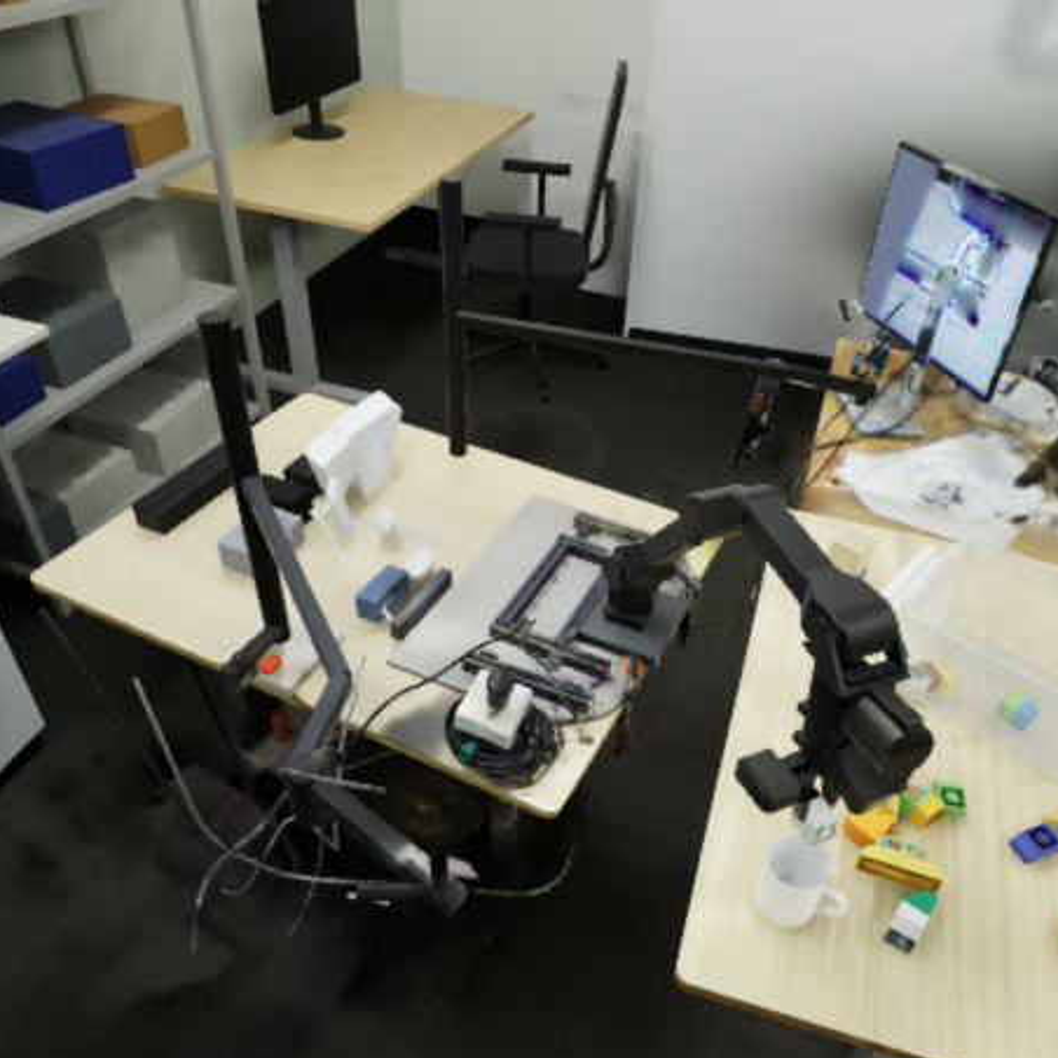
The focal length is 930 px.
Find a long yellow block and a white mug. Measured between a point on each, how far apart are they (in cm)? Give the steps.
Long yellow block: pixel (885, 857), depth ~ 108.7 cm
White mug: pixel (785, 871), depth ~ 109.0 cm
Offset across the image ~ 11.9 cm
Depth offset = 109.0 - 108.7 = 0.3 cm
Straight-line distance = sqrt(offset across the image**2 + depth offset**2) = sqrt(11.9**2 + 0.3**2) = 11.9 cm
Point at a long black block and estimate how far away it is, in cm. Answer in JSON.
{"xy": [169, 506], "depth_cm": 150.9}
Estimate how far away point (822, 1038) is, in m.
1.791
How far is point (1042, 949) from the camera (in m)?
1.046
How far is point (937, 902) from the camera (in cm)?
108.3
